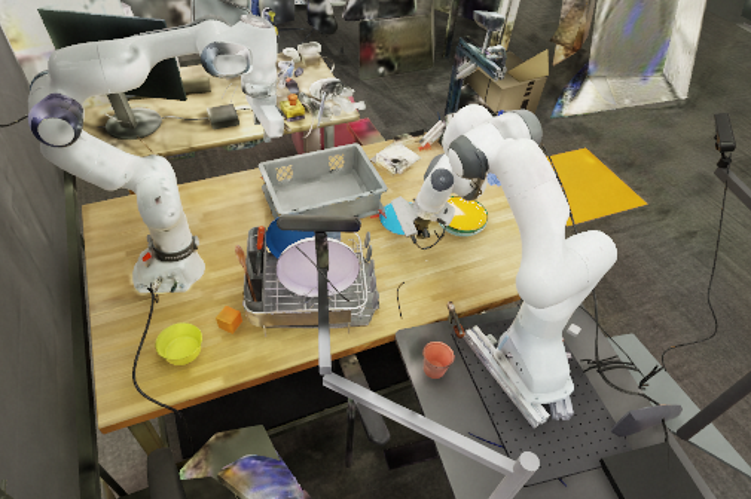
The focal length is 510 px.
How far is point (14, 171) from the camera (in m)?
1.584
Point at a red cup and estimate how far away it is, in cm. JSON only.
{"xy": [440, 361], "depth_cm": 141.7}
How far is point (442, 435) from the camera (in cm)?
90.3
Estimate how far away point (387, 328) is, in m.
1.558
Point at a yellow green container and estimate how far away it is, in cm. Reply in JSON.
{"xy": [180, 340], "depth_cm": 150.6}
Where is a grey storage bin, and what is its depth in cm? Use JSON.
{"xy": [320, 181], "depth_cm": 199.4}
